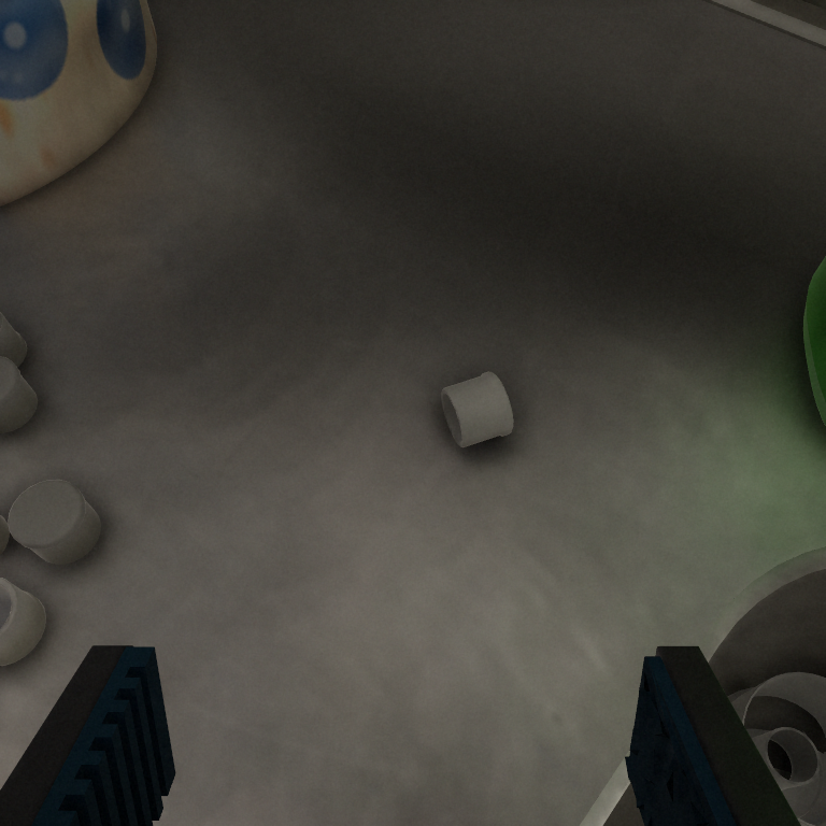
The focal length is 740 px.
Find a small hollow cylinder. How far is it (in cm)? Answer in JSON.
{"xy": [485, 394], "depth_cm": 22.4}
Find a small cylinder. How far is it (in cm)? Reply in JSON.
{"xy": [44, 527], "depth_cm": 20.6}
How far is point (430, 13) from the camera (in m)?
0.36
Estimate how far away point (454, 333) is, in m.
0.26
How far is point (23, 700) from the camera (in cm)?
19.8
